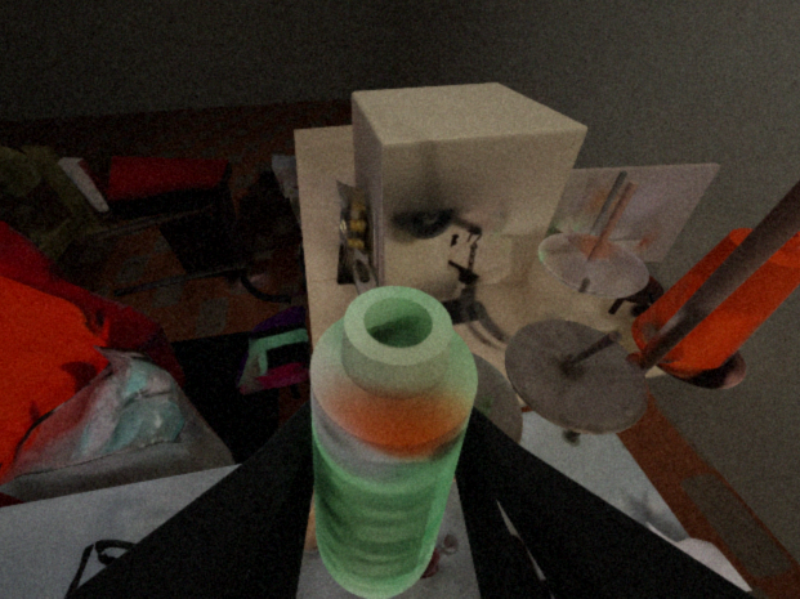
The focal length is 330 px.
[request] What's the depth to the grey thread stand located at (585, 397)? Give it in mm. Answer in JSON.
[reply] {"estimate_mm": 270}
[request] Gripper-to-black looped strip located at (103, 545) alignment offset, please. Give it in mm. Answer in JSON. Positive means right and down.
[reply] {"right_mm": -257, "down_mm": 266}
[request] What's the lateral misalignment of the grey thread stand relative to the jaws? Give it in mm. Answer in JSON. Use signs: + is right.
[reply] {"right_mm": 168}
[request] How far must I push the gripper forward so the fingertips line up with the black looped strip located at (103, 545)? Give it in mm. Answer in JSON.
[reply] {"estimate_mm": 103}
